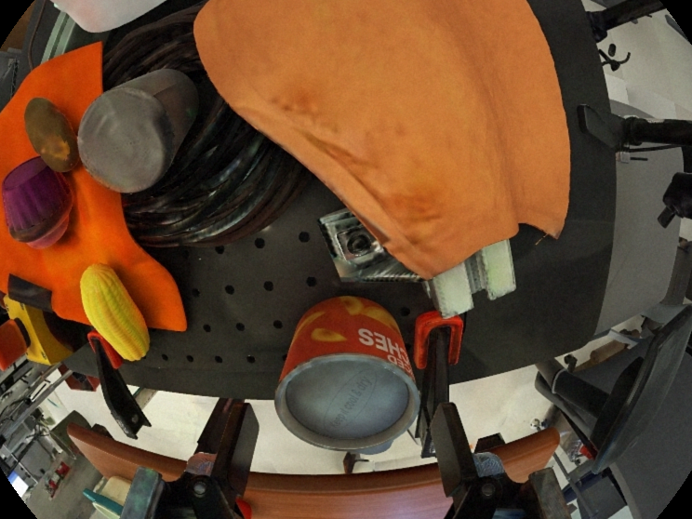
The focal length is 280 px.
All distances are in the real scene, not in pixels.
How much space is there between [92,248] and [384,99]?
17.2 centimetres

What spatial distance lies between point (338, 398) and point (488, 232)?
9.6 centimetres

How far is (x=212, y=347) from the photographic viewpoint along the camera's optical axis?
0.554 ft

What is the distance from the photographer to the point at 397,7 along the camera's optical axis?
0.073 m

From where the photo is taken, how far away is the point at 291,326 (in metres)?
0.163

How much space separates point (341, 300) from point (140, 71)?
17.8 cm

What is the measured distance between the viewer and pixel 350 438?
0.124m

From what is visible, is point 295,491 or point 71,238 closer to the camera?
point 71,238

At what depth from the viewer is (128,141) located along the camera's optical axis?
73mm

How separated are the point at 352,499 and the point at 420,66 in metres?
0.290

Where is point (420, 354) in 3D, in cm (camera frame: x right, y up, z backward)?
(4.4, -5.6, -15.4)

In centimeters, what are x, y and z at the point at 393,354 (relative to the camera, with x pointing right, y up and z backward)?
(2.0, -4.0, -11.2)

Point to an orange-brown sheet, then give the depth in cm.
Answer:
[463,96], 8.4 cm

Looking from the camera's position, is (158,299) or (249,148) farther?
(158,299)

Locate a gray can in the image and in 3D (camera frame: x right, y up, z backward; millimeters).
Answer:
[125, 132], at (-78, 45, -70)

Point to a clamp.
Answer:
[124,405]

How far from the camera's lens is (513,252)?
0.530 feet

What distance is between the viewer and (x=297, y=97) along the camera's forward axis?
0.288 feet

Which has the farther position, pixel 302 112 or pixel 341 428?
pixel 341 428

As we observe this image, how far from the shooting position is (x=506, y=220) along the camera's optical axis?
0.099 meters
